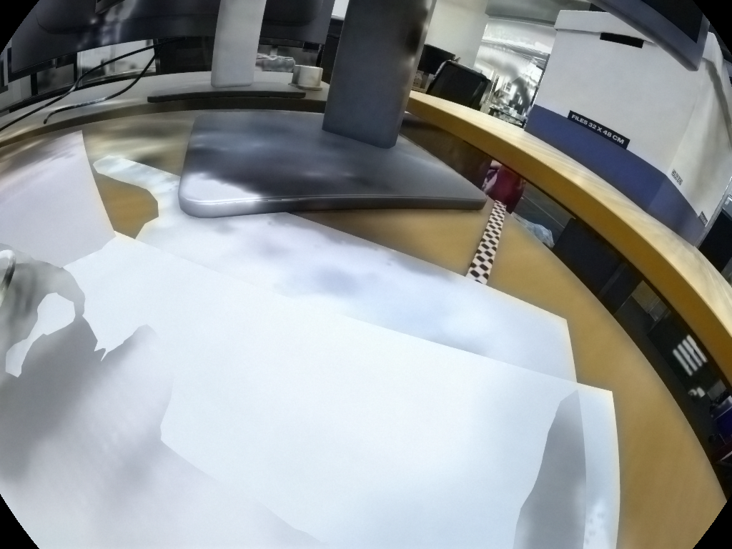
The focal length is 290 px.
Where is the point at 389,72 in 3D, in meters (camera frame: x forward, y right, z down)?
(0.187, 0.018, -0.154)

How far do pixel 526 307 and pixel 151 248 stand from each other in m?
0.164

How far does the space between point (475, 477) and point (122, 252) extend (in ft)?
0.480

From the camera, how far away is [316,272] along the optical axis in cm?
10.9

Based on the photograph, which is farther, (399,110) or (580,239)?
(580,239)

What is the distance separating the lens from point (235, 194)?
125 millimetres

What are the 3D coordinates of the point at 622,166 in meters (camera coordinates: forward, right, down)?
(0.304, 0.390, -0.164)

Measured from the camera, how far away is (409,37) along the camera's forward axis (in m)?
0.166

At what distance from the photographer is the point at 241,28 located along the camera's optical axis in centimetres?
28.4

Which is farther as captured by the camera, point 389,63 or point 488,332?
point 389,63

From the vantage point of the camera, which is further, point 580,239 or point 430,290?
point 580,239

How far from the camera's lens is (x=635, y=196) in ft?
0.954

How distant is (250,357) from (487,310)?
0.294 ft

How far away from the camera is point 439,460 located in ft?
0.207

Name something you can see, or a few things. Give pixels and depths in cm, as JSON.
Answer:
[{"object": "checkered strap", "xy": [490, 236], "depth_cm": 16.4}, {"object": "white cup", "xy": [307, 77], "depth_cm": 44.1}, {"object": "monitor", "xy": [304, 156], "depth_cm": 17.6}]

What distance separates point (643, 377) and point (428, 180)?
0.187 metres

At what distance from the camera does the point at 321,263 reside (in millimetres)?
113

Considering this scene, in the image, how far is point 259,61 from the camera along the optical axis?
1058mm
